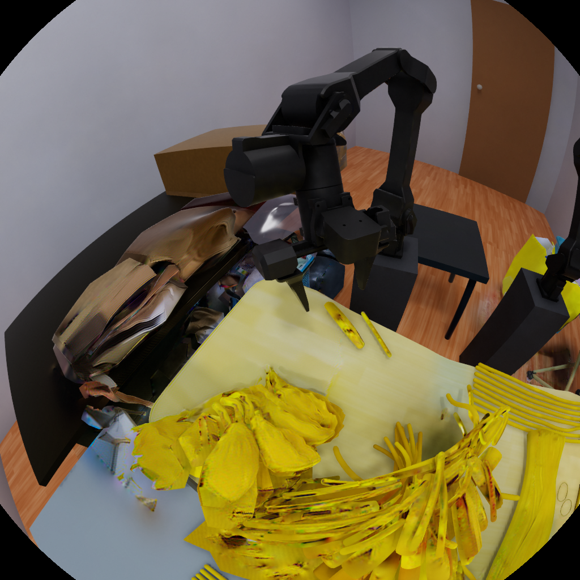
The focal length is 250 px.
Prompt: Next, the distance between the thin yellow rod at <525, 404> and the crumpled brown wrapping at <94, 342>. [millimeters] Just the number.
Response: 737

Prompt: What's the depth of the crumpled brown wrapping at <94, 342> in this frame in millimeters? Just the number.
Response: 334

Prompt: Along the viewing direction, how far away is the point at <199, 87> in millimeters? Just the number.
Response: 927

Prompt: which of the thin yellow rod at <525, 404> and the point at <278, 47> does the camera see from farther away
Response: point at <278, 47>

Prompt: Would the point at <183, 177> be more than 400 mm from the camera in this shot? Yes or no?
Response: yes

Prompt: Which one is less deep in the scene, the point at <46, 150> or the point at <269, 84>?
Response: point at <46, 150>

